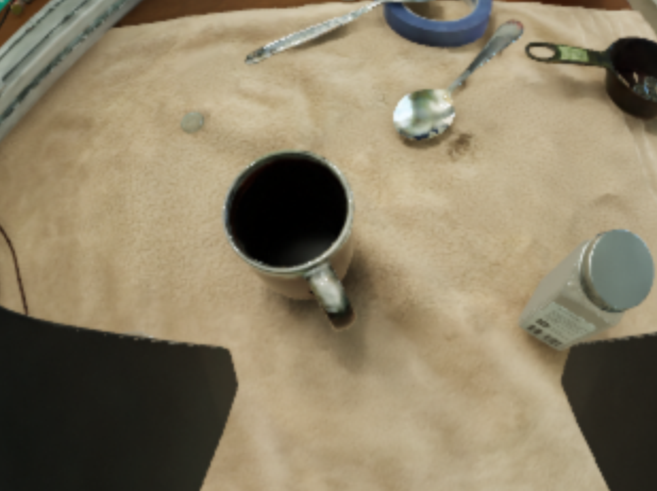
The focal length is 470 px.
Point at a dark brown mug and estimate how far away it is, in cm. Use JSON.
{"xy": [292, 234], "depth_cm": 33.0}
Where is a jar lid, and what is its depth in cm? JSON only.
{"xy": [628, 275], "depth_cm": 21.5}
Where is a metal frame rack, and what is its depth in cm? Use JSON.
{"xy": [35, 47], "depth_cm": 39.0}
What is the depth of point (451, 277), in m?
0.32
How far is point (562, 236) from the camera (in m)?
0.34
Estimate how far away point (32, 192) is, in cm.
34.7
